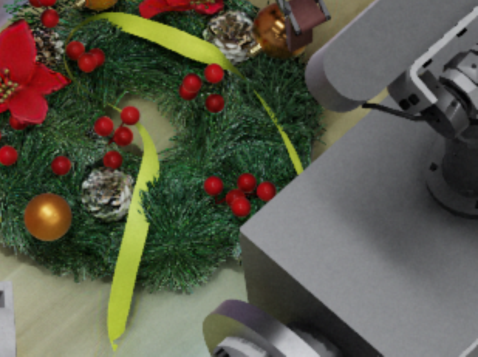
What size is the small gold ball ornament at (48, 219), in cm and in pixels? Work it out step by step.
True size ≈ 3.9 cm
Edges: (48, 193), (48, 241)
Size in pixels = 241 − 193 = 48 px
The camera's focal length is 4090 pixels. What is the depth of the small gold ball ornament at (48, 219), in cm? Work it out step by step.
Depth = focal length × true size ÷ size in pixels = 4090 × 3.9 ÷ 48 = 332.3 cm
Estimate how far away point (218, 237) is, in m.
3.34
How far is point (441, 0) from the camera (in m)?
2.49
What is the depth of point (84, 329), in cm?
334.5
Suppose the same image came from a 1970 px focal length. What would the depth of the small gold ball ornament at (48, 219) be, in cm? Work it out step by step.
Depth = focal length × true size ÷ size in pixels = 1970 × 3.9 ÷ 48 = 160.1 cm
